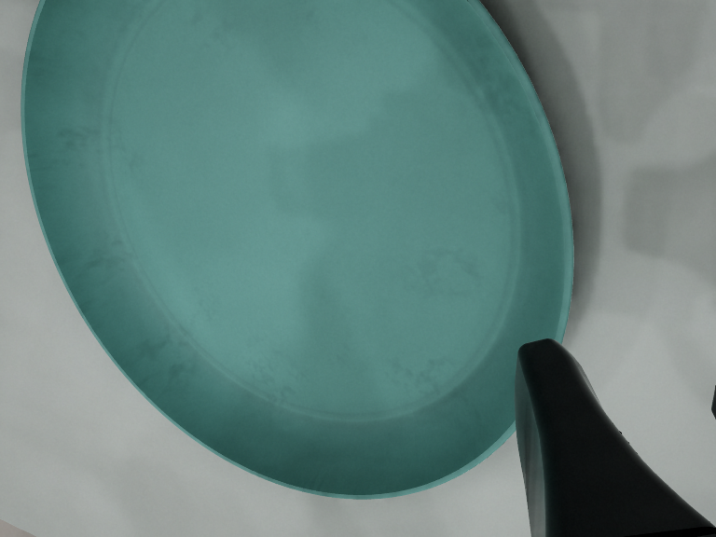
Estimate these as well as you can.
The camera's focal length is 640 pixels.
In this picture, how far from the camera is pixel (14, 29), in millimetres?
252 millimetres
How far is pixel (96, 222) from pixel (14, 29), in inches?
3.2 inches
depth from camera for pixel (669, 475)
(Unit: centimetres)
19.5 centimetres
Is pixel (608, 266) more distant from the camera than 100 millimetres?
Yep
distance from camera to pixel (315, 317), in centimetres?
23.1 centimetres
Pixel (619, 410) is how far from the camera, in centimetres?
19.4 centimetres
